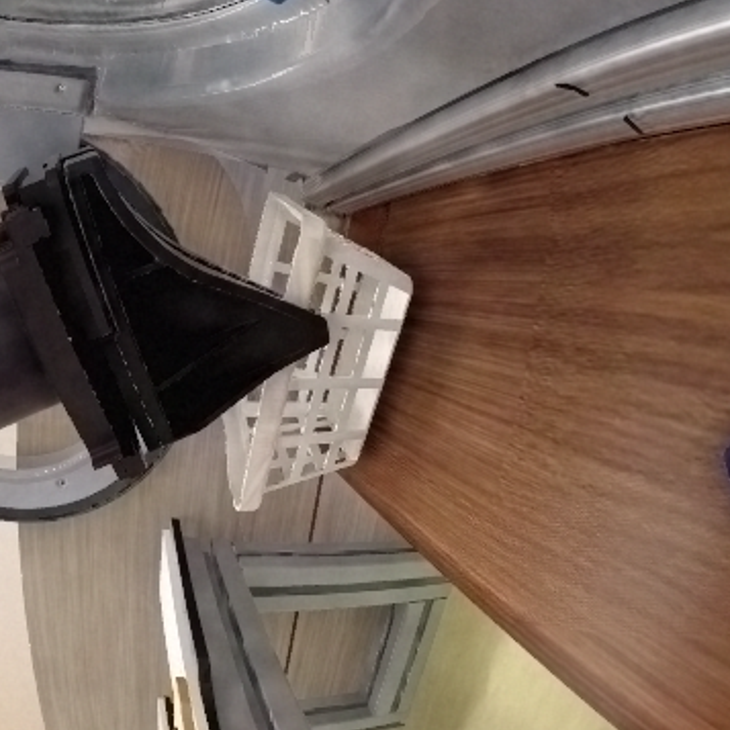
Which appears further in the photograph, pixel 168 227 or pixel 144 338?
pixel 168 227

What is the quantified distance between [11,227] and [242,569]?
268mm

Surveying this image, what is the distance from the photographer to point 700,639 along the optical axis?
3.71 inches

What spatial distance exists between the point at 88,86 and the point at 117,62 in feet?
0.061

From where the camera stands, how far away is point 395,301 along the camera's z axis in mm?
245

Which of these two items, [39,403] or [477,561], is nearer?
[39,403]

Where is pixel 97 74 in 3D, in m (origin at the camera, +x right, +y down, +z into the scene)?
(-0.133, -0.147, 0.196)

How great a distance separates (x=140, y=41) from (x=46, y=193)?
0.133 m

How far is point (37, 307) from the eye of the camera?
0.362 ft

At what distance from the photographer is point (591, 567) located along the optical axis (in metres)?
0.132

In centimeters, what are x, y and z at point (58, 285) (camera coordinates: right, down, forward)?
(-8.3, -2.2, 11.6)

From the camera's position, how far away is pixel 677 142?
0.388ft

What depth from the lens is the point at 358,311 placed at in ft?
0.941

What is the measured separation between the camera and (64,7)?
0.161 metres

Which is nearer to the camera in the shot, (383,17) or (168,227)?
(383,17)

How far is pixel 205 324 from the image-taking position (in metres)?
0.169

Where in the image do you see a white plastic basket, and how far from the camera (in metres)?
(381, 297), 0.223 metres

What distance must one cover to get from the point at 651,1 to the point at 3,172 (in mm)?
266
